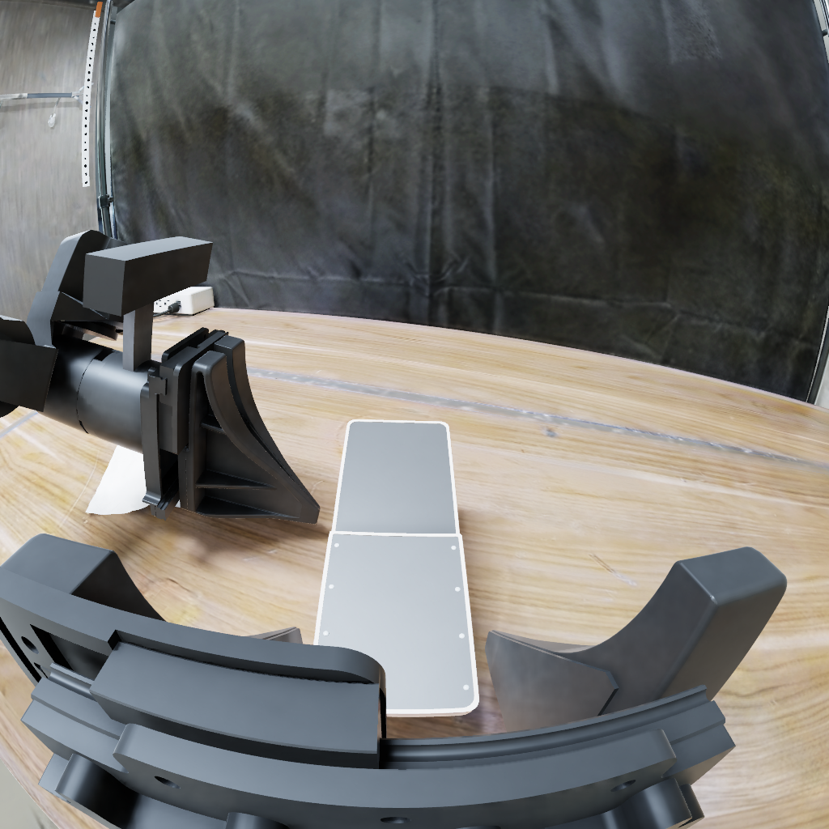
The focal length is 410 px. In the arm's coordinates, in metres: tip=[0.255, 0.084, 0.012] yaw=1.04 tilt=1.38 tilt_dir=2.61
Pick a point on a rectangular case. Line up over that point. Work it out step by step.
Rectangular case: at (380, 495)
Spot straight below the gripper: (394, 645)
Error right in the picture ≈ -0.007 m
Error up in the picture ≈ 0.078 m
Picture right, in the arm's axes = (cos(yaw), sin(yaw)) = (cos(1.04), sin(1.04)) = (0.506, 0.862)
Picture up, in the arm's axes = (-sin(yaw), cos(yaw)) = (-0.862, 0.506)
Move = error right × picture right + error up × picture up = -0.007 × (0.506, 0.862) + 0.078 × (-0.862, 0.506) = (-0.071, 0.033) m
Goal = tip + move = (0.255, 0.084) + (-0.071, 0.033) = (0.184, 0.117) m
Distance to move = √((-0.071)² + 0.033²) = 0.078 m
Lined up to begin with (within 0.02 m)? 0.078 ≥ 0.02, so no
